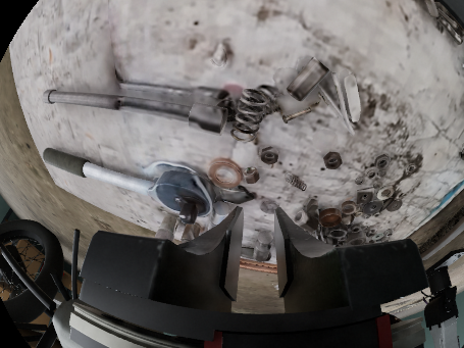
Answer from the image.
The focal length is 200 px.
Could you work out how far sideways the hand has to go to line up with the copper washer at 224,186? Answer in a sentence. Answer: The side-to-side move that centers the gripper on the copper washer at 224,186 is 1.3 inches to the left.
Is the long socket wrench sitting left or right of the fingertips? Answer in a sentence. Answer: Measured against the claw, the long socket wrench lies left.
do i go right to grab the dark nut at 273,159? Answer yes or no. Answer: yes
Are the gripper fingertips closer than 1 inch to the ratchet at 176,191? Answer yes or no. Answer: no
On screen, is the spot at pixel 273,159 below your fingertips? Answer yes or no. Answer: No.
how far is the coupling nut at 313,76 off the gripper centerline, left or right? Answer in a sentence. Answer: Relative to the jaws, the side-to-side position of the coupling nut at 313,76 is 1.3 inches to the right.
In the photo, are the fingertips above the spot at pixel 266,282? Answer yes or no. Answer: Yes.
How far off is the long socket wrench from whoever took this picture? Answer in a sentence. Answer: Seen from the camera, the long socket wrench lies at a depth of 4.6 inches.
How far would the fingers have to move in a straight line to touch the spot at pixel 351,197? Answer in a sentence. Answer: The spot at pixel 351,197 lies roughly 4.0 inches from the fingertips.
